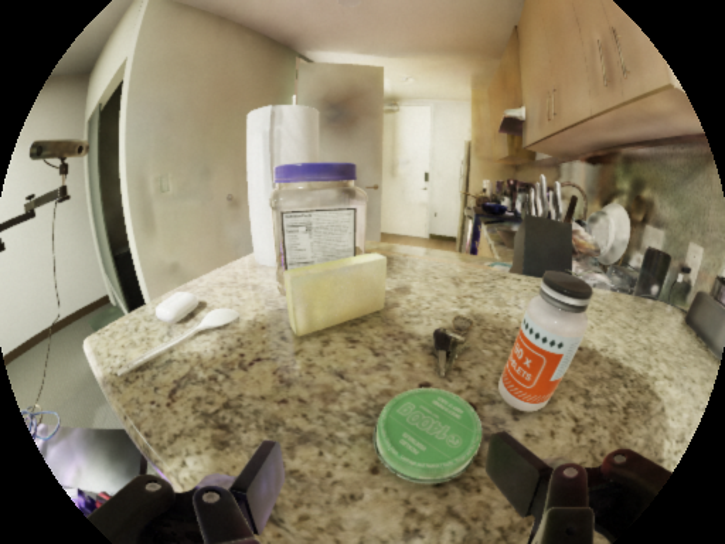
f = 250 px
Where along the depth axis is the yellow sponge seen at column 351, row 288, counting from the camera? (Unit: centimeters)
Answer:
27.4 cm.
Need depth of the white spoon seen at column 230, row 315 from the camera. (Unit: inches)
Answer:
10.6 in.
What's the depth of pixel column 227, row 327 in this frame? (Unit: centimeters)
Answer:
26.0 cm.
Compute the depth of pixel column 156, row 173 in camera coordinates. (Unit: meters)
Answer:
1.074 m.
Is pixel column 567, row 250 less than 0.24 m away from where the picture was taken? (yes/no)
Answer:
No.
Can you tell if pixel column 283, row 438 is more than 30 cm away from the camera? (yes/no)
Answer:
No.
